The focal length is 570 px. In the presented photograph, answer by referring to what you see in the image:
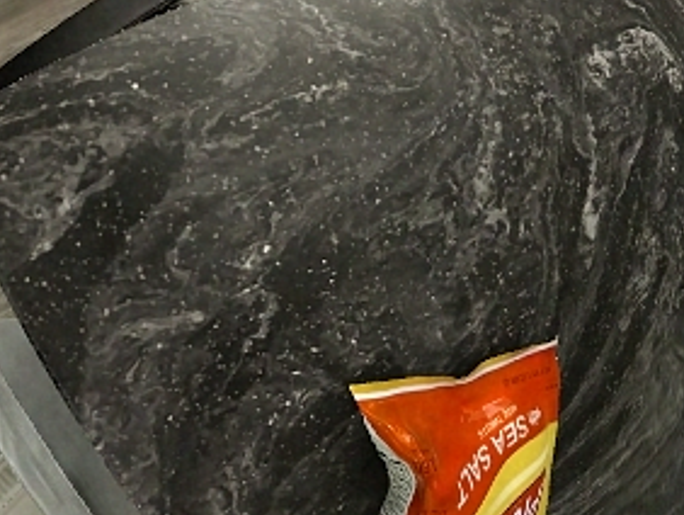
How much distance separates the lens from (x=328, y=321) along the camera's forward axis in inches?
8.88

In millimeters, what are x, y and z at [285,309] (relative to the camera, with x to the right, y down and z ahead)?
(-22, 20, 220)

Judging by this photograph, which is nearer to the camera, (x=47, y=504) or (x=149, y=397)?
(x=149, y=397)

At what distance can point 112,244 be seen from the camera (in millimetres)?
198

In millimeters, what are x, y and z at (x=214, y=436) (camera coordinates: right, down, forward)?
(-48, 68, 207)

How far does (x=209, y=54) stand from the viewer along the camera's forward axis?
0.214 metres

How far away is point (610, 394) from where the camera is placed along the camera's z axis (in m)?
0.279

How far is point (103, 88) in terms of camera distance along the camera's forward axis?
19.9 cm

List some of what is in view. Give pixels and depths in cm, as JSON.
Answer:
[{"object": "chips packet", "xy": [474, 504], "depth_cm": 20.2}]

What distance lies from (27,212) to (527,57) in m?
0.242

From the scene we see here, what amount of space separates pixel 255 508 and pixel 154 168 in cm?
13.8

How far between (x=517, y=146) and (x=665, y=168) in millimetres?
118

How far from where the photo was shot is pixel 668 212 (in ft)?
0.996

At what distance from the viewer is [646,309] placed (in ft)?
0.958

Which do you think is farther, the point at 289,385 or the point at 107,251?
the point at 289,385

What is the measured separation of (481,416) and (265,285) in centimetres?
10.3

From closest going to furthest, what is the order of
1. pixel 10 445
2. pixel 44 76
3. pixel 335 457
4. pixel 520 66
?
pixel 44 76, pixel 335 457, pixel 520 66, pixel 10 445

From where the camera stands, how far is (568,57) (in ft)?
0.923
